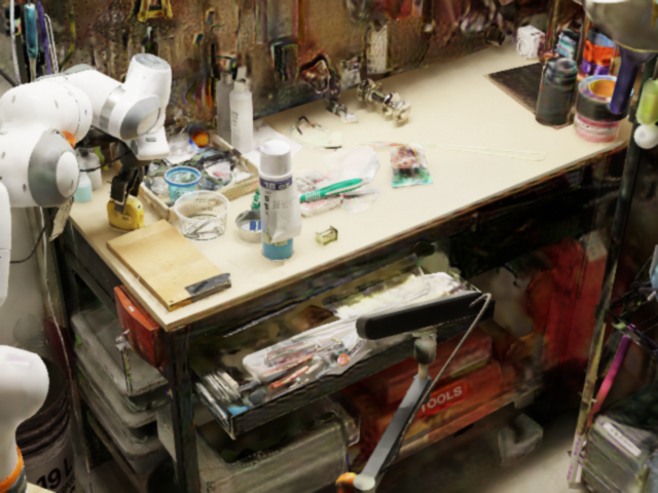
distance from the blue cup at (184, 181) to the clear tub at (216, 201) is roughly 0.4 feet
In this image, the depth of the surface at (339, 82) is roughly 9.0 feet.
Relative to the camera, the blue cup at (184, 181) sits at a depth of 7.7 feet.
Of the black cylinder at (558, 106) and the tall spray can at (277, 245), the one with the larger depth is the black cylinder.
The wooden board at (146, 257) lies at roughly 7.0 feet from the camera.
